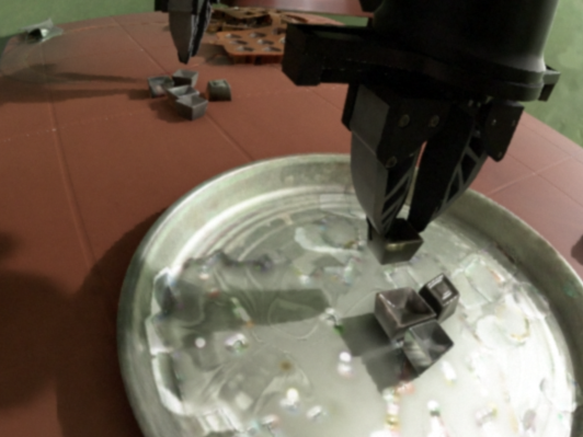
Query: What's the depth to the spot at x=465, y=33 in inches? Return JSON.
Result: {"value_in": 4.7}
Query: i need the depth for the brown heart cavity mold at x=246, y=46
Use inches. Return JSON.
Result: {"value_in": 20.9}
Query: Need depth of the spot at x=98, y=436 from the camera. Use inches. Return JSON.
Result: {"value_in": 5.8}
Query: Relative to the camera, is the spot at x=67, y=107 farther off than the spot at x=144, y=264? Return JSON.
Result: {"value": true}
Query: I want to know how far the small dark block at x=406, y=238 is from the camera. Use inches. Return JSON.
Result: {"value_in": 8.4}
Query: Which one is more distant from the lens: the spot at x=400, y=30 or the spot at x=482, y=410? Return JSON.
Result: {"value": "spot at x=482, y=410"}
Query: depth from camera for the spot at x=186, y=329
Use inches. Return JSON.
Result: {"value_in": 7.8}
